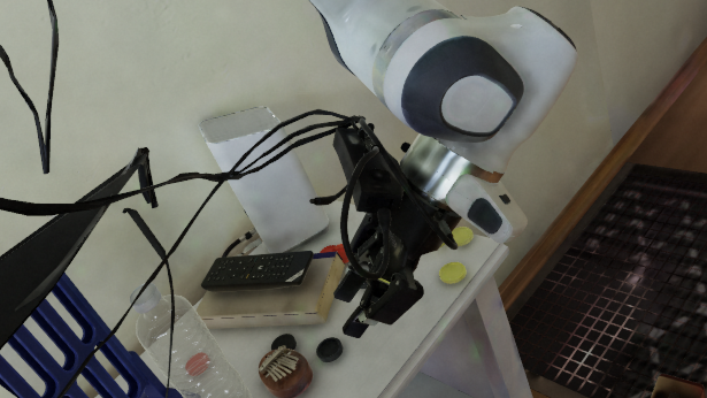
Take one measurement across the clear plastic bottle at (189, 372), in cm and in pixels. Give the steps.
True size ≈ 6.0 cm
Opposite edges: (171, 385), (221, 351)
Apparent size = √((221 - 171)² + (385 - 351)²) = 60 px
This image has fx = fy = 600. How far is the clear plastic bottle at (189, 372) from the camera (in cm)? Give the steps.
Depth = focal length · true size / apparent size = 600 · 6.0 / 60 = 60.0 cm
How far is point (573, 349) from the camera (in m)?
1.30
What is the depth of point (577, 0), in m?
1.46
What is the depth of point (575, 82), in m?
1.51
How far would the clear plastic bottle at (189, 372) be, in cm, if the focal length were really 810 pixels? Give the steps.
Depth = focal length · true size / apparent size = 810 · 6.0 / 60 = 81.0 cm
